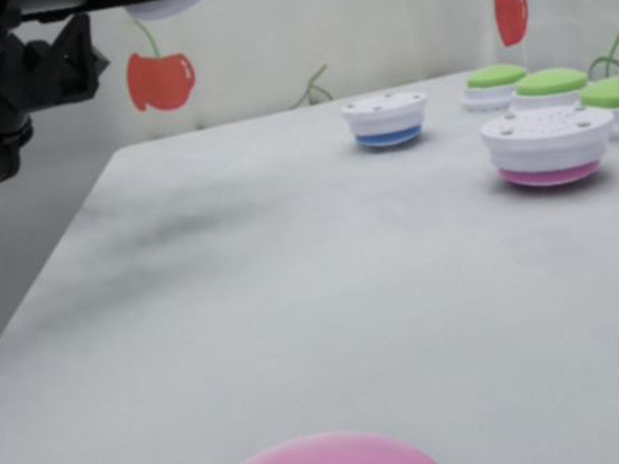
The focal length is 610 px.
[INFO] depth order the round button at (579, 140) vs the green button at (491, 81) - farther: the green button
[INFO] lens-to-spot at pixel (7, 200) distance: 943 millimetres
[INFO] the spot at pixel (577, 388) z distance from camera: 212 millimetres
